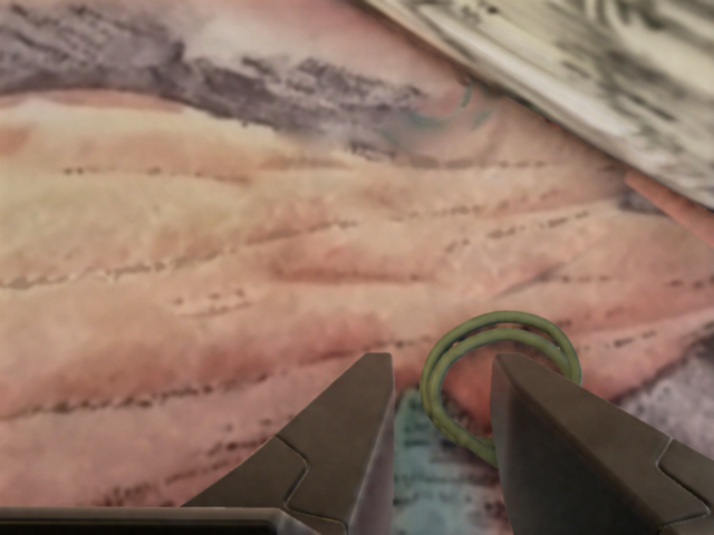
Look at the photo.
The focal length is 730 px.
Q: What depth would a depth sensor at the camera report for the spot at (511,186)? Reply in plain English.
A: The spot at (511,186) sits about 13.3 cm away.
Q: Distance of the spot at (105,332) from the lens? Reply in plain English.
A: Roughly 12.7 cm from the viewpoint.
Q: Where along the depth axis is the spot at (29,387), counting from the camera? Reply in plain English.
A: 12.5 cm from the camera.
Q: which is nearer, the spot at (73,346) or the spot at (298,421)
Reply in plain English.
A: It looks like the spot at (298,421) is nearer.
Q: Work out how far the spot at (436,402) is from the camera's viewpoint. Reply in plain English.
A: That's 11.9 cm.
